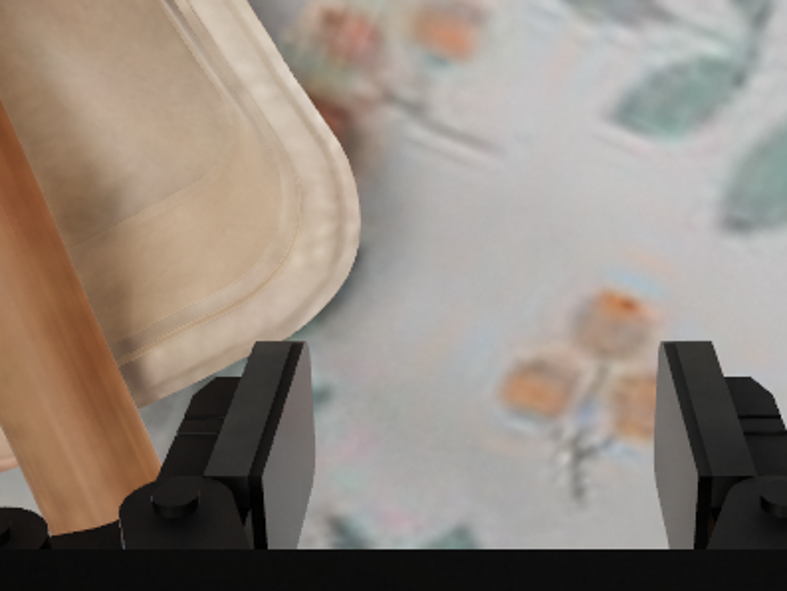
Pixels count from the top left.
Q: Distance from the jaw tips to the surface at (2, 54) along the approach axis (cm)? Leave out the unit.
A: 13.5
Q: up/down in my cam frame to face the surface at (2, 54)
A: up
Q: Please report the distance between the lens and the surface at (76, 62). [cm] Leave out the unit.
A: 31.1
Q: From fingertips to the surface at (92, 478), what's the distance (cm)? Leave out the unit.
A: 11.8
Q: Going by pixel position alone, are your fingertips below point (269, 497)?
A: no
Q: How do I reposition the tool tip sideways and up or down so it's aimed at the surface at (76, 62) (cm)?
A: 9.1 to the left, 1.2 up
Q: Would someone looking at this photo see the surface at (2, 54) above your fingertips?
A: yes
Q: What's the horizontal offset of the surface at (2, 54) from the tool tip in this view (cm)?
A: 10.7 to the left
